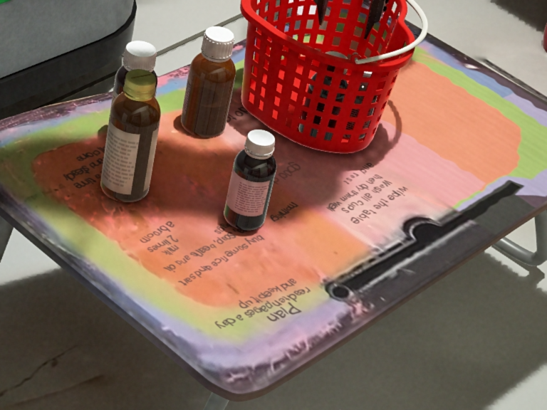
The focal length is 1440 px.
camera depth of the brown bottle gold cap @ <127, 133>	1.4 meters
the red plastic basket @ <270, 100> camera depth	1.6 meters
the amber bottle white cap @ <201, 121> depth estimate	1.5 meters
